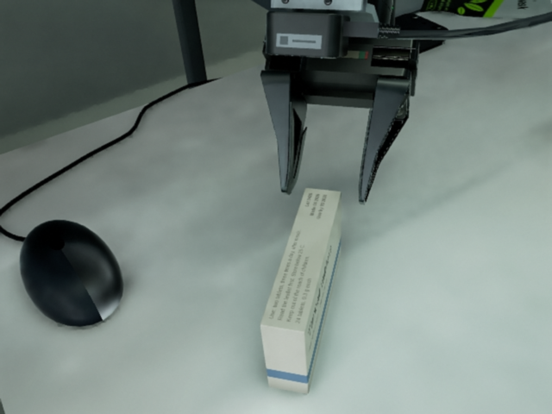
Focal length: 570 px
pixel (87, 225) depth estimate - 47.5 cm.
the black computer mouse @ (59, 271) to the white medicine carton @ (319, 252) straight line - 18.3 cm.
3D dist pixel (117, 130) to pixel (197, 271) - 22.3 cm.
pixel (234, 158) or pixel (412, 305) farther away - Pixel (234, 158).
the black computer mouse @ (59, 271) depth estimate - 39.6 cm.
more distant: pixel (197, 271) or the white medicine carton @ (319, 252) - Pixel (197, 271).
